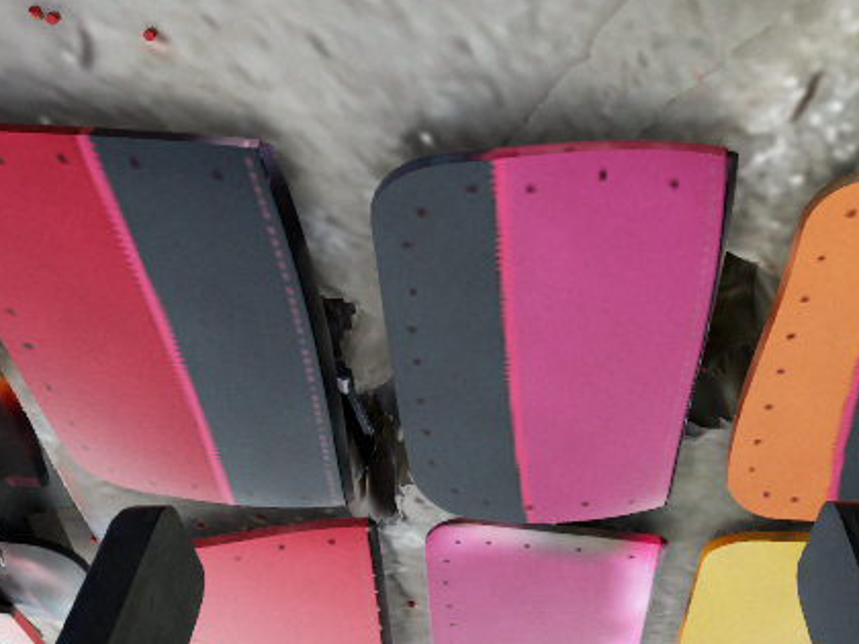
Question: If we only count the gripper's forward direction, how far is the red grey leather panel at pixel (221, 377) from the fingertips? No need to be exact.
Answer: 5 cm

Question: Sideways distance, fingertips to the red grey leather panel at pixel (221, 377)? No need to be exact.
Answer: 6 cm to the left

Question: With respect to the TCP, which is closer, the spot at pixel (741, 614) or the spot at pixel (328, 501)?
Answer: the spot at pixel (328, 501)

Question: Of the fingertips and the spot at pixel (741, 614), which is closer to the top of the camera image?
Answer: the fingertips

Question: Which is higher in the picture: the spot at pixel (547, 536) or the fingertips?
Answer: the fingertips

